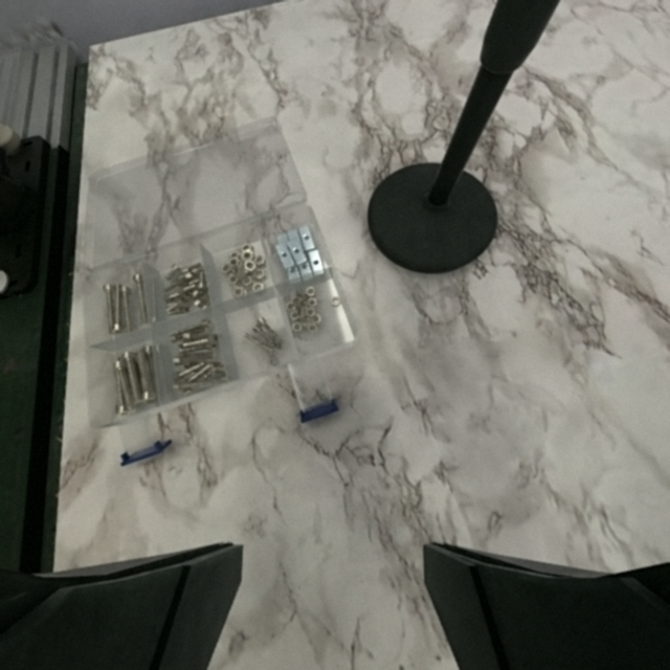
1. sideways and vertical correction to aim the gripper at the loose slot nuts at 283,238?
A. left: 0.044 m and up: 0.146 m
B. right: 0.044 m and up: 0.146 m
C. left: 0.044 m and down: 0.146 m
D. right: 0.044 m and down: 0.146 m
A
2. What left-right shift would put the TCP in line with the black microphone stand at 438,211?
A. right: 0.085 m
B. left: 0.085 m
A
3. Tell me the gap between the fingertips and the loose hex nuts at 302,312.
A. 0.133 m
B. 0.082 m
A
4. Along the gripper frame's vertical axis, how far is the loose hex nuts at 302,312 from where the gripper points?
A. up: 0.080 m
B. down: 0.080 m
A
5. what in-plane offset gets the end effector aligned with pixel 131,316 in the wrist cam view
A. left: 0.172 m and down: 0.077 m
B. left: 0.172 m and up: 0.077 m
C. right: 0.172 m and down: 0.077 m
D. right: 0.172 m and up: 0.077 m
B
